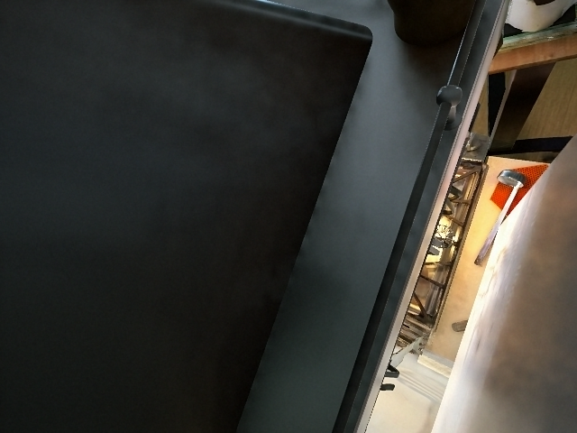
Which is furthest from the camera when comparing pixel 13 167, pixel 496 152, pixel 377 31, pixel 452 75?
pixel 496 152

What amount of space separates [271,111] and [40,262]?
163 mm

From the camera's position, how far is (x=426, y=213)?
19.6 cm

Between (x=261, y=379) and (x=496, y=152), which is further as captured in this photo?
(x=496, y=152)

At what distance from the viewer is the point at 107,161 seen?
0.154 m

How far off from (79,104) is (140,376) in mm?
164

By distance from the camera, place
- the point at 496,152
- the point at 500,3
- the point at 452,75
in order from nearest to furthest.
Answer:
the point at 452,75 → the point at 500,3 → the point at 496,152

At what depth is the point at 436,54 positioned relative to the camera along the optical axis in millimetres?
217

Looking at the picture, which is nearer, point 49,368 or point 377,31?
point 49,368

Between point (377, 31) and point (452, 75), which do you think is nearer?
point (452, 75)

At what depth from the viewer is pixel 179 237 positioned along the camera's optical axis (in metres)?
0.181

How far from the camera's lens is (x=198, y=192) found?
0.602 ft

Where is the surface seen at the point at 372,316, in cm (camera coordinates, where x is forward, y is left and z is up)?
(16.7, -5.0, -5.9)

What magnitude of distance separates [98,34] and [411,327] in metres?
0.940

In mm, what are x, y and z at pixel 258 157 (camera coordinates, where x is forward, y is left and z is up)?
(203, 22, 42)

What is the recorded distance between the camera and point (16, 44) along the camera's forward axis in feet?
0.423

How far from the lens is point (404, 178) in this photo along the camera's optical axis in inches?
8.21

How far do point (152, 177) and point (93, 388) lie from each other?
0.424ft

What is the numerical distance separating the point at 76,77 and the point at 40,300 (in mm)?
116

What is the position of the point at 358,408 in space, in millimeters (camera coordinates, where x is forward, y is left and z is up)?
(189, -47, -128)

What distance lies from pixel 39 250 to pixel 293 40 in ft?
0.671

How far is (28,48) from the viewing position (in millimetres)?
131

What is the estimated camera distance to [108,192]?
157 mm
